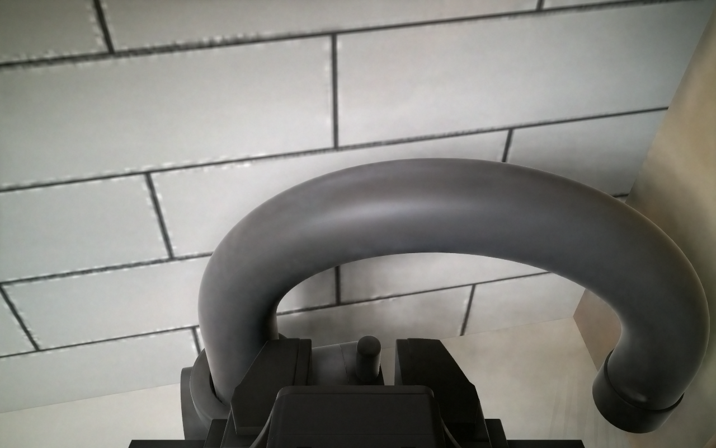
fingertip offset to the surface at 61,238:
8 cm left; 3 cm up; 2 cm forward
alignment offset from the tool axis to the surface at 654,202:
9 cm right; 3 cm up
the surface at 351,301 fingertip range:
6 cm
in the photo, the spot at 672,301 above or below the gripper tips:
above
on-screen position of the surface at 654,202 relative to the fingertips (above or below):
above
